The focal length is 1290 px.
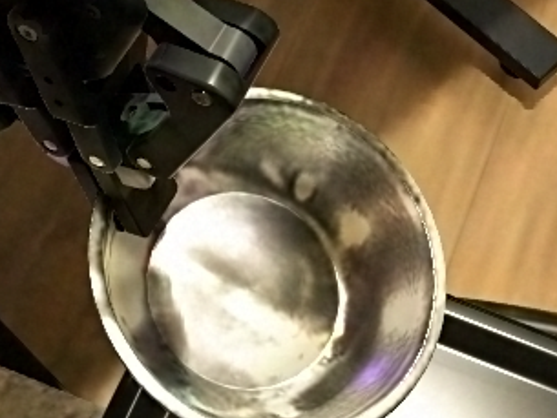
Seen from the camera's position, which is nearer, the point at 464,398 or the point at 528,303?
the point at 464,398

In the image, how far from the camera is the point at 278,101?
1.356ft

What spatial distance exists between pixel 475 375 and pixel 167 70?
0.28 meters

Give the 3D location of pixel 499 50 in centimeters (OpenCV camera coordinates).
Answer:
(29.4, -21.1, 170.6)

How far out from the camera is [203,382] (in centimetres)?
40.6

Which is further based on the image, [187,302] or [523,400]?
[523,400]

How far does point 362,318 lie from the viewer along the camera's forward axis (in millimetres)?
428

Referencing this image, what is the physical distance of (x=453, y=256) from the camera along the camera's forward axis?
1.65 meters

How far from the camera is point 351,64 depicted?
1776mm

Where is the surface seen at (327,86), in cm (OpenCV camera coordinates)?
(6.7, -16.6, 175.6)

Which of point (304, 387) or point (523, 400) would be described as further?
point (523, 400)

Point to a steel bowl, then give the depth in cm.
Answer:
(324,227), 43.7 cm

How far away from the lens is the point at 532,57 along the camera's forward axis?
5.569ft

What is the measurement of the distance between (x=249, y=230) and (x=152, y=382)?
0.08m

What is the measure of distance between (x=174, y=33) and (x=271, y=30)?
0.02m

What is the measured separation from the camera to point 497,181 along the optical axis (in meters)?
1.70

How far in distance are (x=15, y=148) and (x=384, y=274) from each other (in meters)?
1.31

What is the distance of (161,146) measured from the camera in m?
0.34
